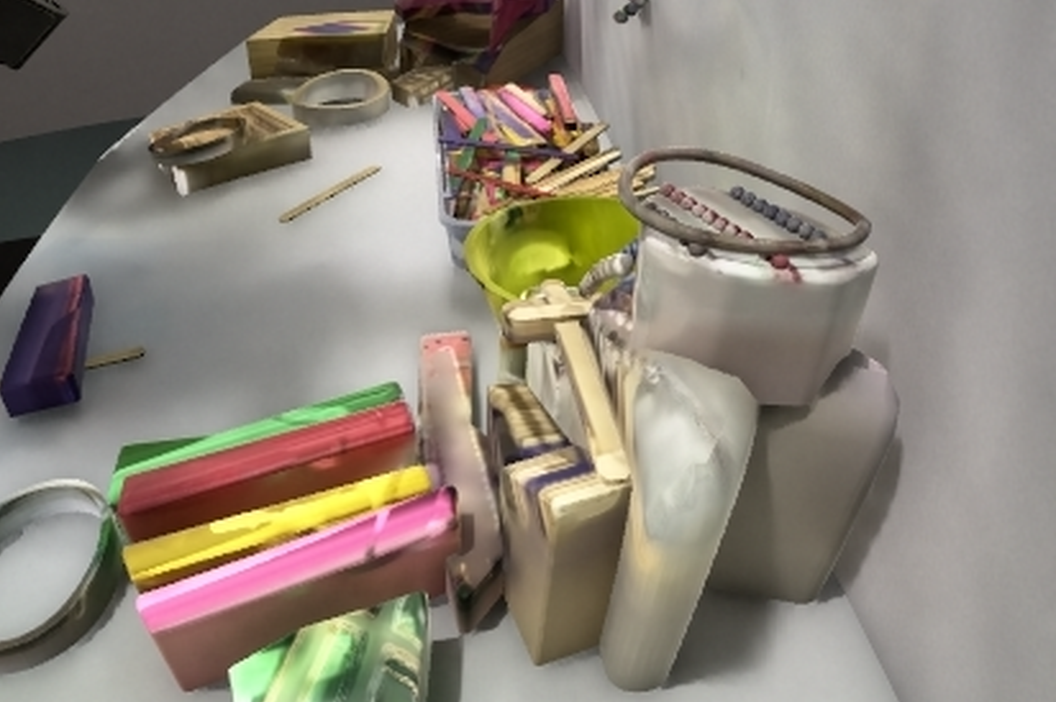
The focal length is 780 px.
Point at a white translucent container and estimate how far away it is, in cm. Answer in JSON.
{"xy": [759, 416], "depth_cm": 22.6}
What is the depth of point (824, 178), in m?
0.258
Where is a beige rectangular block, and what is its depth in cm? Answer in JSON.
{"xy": [544, 572], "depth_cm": 23.2}
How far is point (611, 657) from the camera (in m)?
0.252
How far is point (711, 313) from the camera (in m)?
0.202
